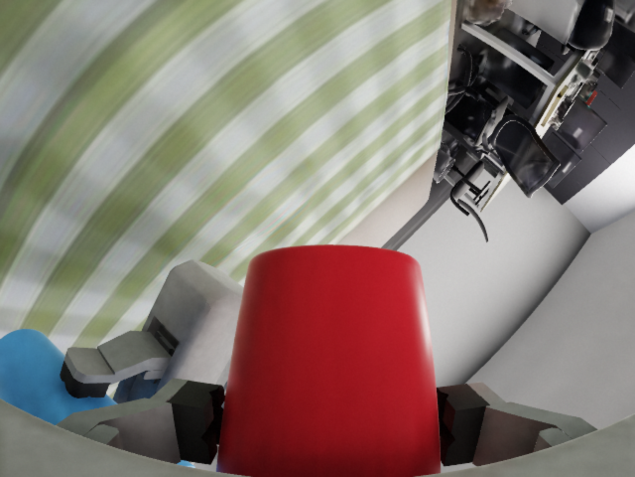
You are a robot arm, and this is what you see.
Weighing the point at (86, 255) against the point at (520, 443) for camera distance, the nearer is the point at (520, 443).
Of the point at (316, 401) and the point at (87, 164), the one nearer the lens is the point at (316, 401).
The range from the camera to the point at (103, 56) is 110mm.
